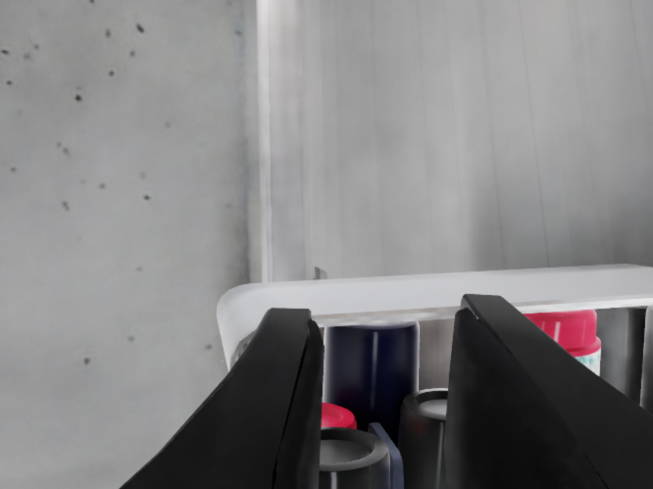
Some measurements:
(1) If you measured from the camera, would the spot at (578,262) or the spot at (454,34) be closer? Answer in a sentence.
Solution: The spot at (578,262) sits closer.
(2) From the camera, how far is the spot at (423,104)? A rough figure will do. Tell me briefly.
Solution: 25 centimetres or so.
(3) What is the depth value of the spot at (270,120)? A rough figure will do. Tell me briefly.
Solution: Roughly 36 centimetres from the viewpoint.
